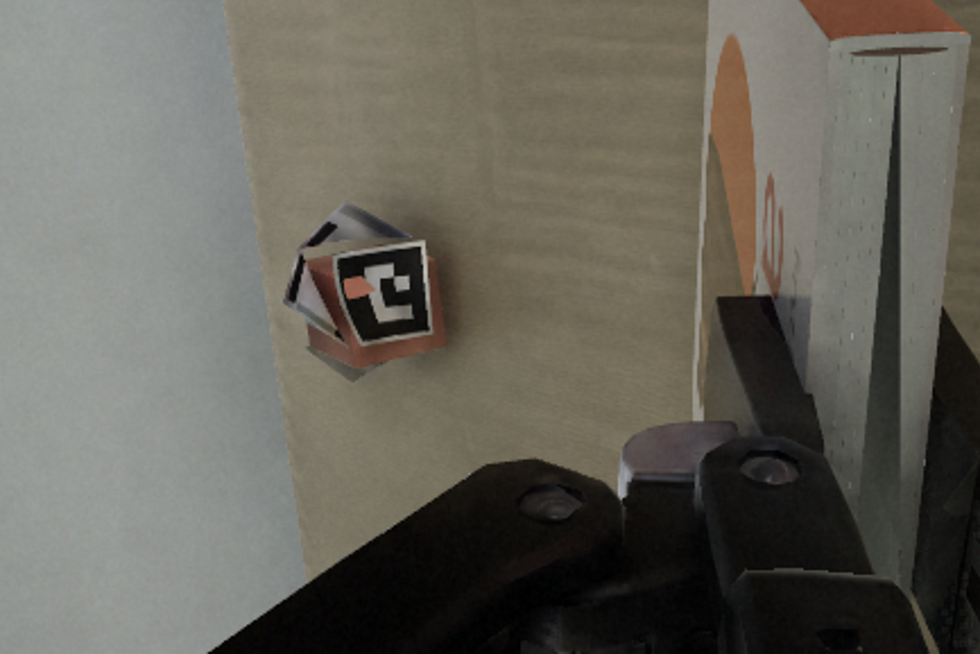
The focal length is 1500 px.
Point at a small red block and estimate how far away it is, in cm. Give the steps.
Position in the image: (354, 290)
Endpoints: (332, 212), (390, 359)
Size in the image = sqrt((390 - 332)^2 + (359 - 212)^2) = 158 px
Real size ≈ 4.4 cm
Depth = focal length * real size / size in the image = 1500 * 4.4 / 158 = 41.8 cm
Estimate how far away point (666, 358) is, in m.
0.340
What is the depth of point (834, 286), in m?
0.139
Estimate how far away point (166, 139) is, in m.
0.577
